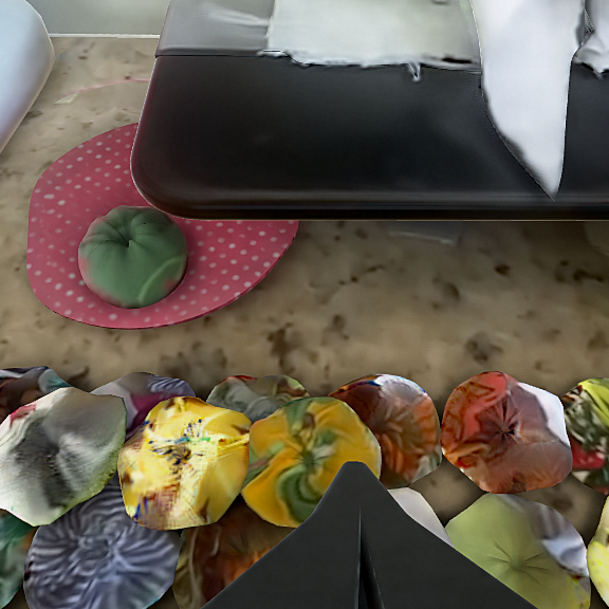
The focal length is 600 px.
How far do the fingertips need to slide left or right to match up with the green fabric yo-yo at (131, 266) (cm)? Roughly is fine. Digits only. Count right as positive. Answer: -7
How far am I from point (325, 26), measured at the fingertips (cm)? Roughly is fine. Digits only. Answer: 13
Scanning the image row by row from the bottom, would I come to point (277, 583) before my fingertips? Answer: yes
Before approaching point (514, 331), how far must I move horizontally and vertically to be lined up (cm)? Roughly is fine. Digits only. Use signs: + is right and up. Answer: +5, +0
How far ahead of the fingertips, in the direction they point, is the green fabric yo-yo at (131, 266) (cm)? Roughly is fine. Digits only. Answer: 8
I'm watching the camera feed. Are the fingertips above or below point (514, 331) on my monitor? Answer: below
